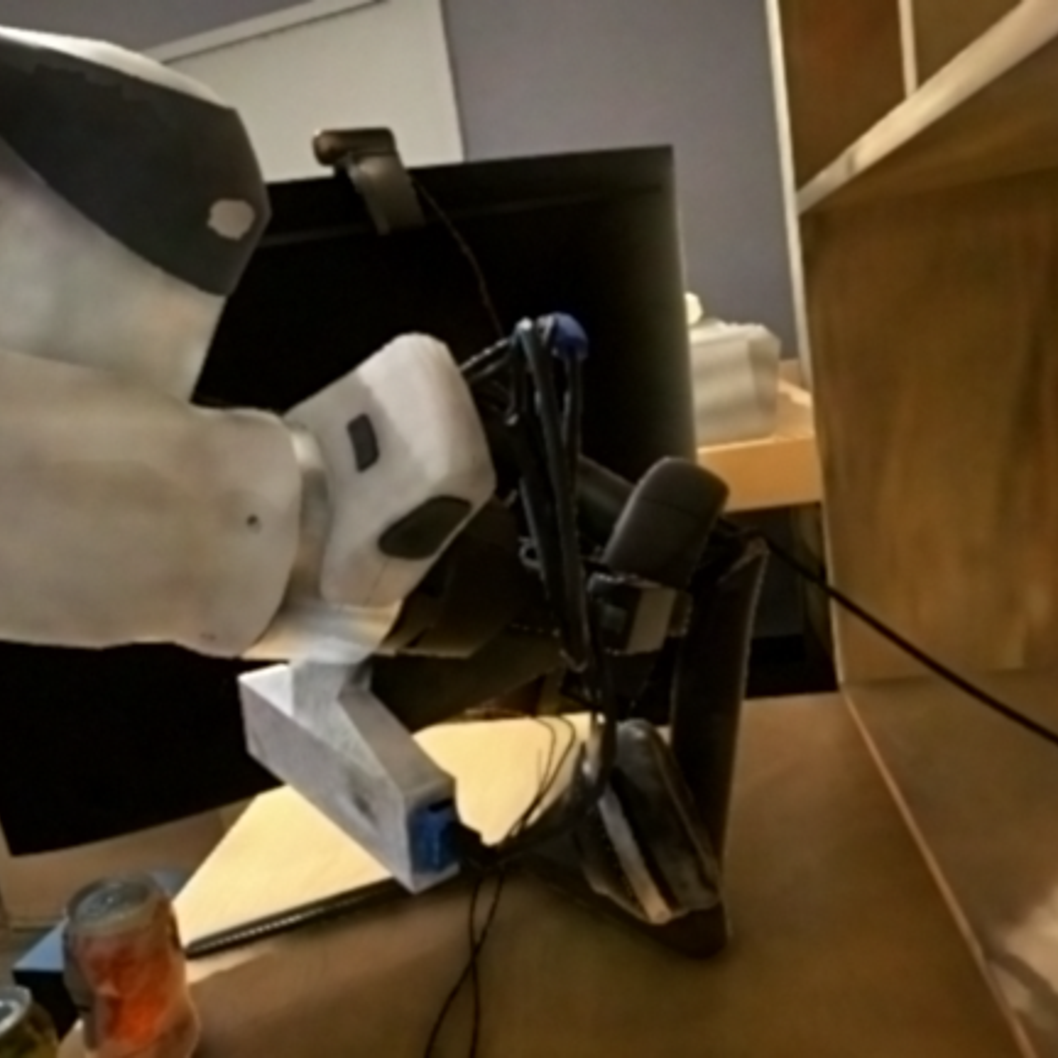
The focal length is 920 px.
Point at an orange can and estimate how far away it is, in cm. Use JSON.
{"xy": [113, 949], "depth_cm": 53.7}
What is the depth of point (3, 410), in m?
0.25
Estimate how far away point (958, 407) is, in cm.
84.4
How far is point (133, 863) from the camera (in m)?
2.11
